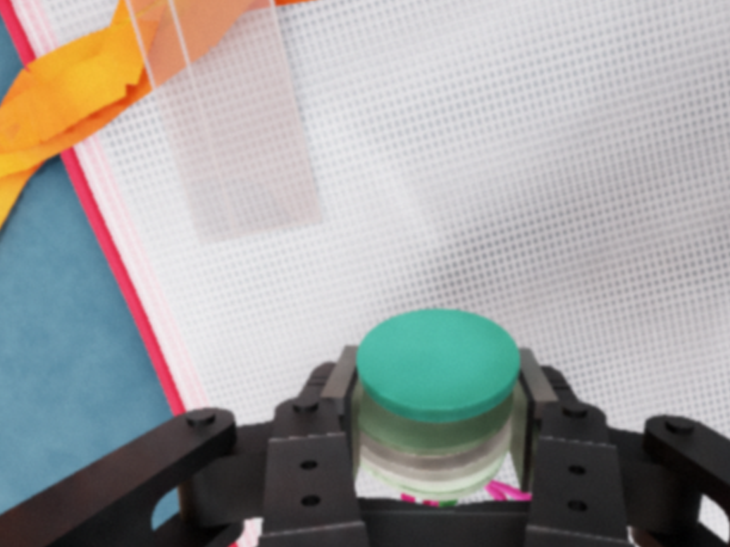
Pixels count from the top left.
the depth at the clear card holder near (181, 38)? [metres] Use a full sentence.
Looking through the camera, the clear card holder near (181, 38) is about 0.202 metres away.

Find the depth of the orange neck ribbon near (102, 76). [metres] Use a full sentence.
Looking through the camera, the orange neck ribbon near (102, 76) is about 0.208 metres away.

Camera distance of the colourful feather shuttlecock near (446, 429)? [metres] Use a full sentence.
The image puts the colourful feather shuttlecock near (446, 429) at a depth of 0.125 metres.

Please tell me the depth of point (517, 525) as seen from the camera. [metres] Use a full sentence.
Relative to the camera, point (517, 525) sits at a depth of 0.076 metres.

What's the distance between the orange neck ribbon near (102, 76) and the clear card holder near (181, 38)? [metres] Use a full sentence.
The 3D distance between the orange neck ribbon near (102, 76) and the clear card holder near (181, 38) comes to 0.030 metres.

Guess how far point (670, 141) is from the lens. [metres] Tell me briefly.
Point (670, 141) appears at a camera distance of 0.199 metres.

